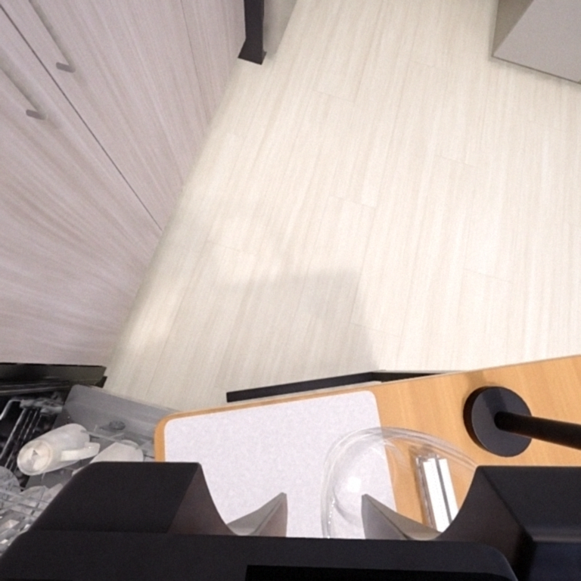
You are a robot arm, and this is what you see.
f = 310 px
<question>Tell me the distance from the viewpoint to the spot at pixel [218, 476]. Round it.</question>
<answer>Maybe 25 centimeters.</answer>
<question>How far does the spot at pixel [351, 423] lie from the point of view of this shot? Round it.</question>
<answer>Roughly 26 centimeters.</answer>
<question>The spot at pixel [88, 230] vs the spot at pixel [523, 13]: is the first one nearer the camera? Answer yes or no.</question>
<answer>Yes</answer>
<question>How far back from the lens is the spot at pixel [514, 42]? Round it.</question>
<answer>It's about 130 centimeters away.</answer>
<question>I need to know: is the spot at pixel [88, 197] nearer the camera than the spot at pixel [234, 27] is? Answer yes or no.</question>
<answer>Yes</answer>
